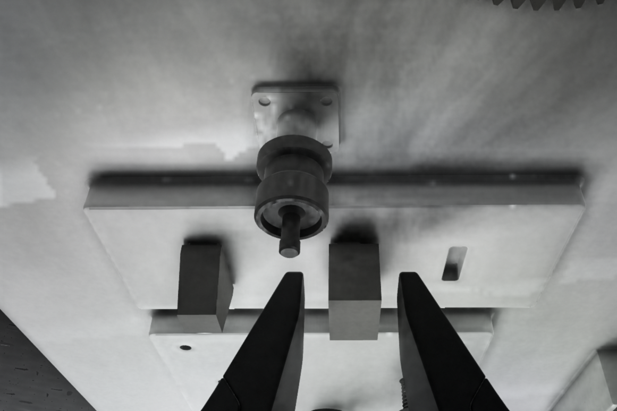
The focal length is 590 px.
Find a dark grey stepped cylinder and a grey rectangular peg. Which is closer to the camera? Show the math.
Dark grey stepped cylinder: at (302, 177), depth ≈ 10.5 cm
Grey rectangular peg: at (346, 311), depth ≈ 14.0 cm
Comparison: 10.5 < 14.0
Closer to the camera: dark grey stepped cylinder
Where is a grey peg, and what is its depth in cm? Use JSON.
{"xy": [202, 267], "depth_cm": 14.3}
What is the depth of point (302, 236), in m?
0.111
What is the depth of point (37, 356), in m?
0.233
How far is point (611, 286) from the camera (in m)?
0.179
